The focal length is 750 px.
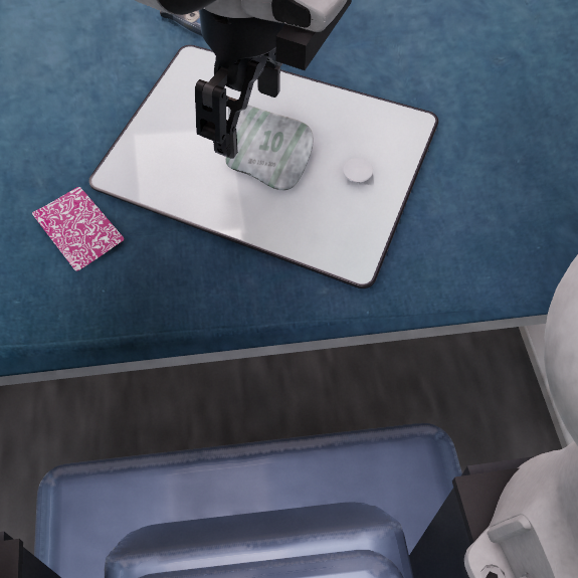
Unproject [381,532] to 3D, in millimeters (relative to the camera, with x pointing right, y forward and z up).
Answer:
(72, 624, -193)

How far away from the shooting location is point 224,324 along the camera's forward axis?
0.66m

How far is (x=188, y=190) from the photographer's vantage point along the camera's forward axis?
733 mm

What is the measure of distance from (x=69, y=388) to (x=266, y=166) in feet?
2.79

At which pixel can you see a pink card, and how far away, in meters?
(75, 222), 0.713 meters

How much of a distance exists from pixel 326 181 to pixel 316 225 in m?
0.06

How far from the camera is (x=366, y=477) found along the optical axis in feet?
3.56

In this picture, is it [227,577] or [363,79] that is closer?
[227,577]

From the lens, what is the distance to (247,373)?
1.45m

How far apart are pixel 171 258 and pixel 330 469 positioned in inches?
20.16

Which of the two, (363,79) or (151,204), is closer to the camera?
(151,204)

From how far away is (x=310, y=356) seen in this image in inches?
57.68

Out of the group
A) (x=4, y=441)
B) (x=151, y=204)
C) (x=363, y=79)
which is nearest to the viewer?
(x=151, y=204)

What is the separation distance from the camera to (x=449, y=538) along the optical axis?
27.27 inches

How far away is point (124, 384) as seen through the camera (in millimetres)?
1428

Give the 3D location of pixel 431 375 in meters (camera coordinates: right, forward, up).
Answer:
(0.264, 1.450, -0.160)

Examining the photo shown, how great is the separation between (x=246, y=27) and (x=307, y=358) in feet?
3.10

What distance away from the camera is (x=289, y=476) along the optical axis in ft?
3.55
